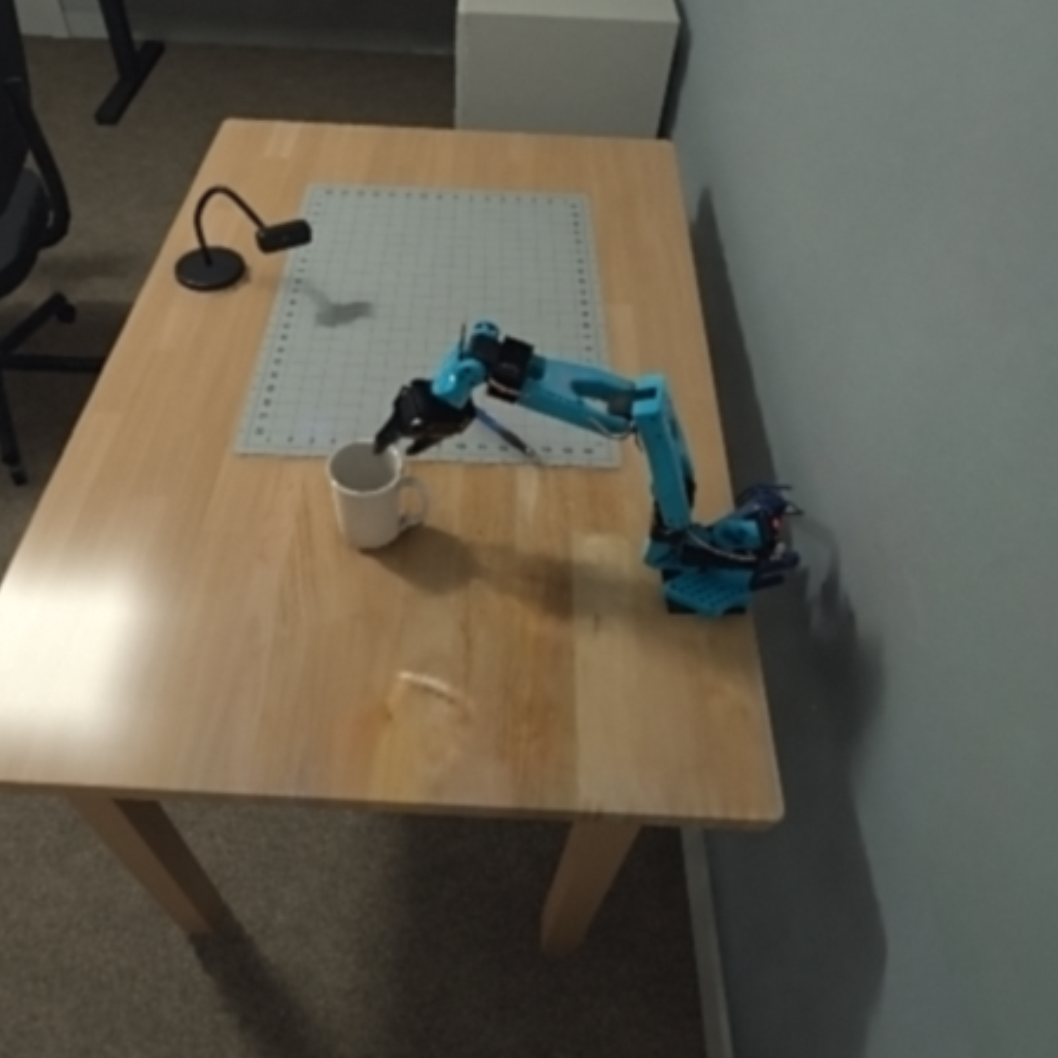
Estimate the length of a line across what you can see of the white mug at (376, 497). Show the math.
Actual size ≈ 10.7 cm
Edge pixels: (342, 446), (398, 531)
Apparent size = √((398 − 342)² + (531 − 446)²) = 102 px
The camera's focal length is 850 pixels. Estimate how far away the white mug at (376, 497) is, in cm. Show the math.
Depth = focal length × actual size ÷ apparent size = 850 × 10.7 ÷ 102 = 89.2 cm
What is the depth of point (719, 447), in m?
1.024
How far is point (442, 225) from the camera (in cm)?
131.2
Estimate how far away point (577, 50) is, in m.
1.760
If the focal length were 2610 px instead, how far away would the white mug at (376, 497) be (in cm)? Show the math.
Depth = focal length × actual size ÷ apparent size = 2610 × 10.7 ÷ 102 = 273.8 cm
